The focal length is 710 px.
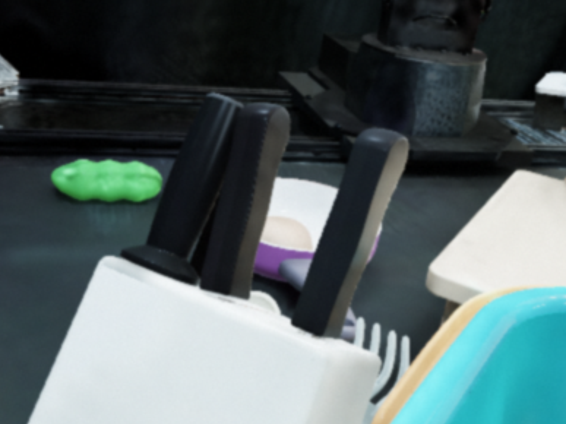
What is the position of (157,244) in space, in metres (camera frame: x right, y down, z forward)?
(-0.035, 0.009, 0.198)

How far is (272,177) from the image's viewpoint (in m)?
0.20

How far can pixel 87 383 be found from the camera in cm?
18.3

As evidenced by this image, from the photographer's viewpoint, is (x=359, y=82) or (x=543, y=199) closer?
(x=543, y=199)

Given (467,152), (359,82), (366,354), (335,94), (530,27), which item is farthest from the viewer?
(530,27)

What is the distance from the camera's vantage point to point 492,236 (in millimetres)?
299

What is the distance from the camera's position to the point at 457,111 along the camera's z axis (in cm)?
68.1

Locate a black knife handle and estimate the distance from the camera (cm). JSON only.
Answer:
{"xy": [246, 171], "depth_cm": 19.1}

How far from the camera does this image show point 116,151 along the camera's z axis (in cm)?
62.2

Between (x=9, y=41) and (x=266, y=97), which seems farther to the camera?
(x=266, y=97)

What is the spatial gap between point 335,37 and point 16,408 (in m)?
0.63

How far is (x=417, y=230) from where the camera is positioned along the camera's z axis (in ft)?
1.85

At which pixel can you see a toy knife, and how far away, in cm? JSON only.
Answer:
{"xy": [359, 183], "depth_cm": 17.9}

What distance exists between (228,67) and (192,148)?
2.240ft

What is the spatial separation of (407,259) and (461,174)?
0.21m

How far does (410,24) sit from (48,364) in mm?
479

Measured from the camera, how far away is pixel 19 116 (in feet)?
2.29

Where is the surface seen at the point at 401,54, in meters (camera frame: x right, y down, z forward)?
(0.110, -0.146, 0.660)

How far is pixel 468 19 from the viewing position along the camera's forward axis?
0.69 m
